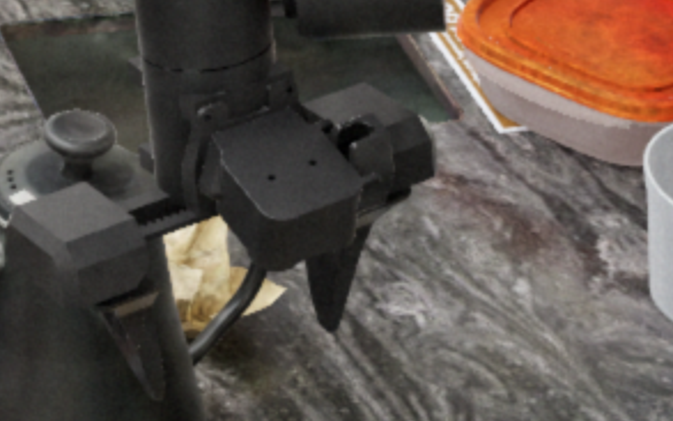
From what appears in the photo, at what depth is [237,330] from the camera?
5.841ft

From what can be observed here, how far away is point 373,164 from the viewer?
144.0 centimetres

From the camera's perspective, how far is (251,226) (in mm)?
1426

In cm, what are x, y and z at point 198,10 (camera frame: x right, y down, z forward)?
(-5.7, -8.2, 142.5)

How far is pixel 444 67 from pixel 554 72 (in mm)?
117

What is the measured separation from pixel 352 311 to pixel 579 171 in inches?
7.93

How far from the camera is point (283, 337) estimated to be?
5.839 feet

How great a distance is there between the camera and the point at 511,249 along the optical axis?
1.870m

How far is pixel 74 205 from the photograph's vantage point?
1.463 m

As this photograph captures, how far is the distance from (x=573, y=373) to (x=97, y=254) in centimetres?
41.3

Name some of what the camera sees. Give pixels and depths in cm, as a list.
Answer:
- red lidded food container (568, 132): 194.2 cm

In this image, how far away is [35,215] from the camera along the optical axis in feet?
4.784

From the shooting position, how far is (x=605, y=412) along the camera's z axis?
175.6cm

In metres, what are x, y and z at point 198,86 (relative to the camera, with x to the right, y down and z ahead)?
(-0.057, -0.052, 1.442)
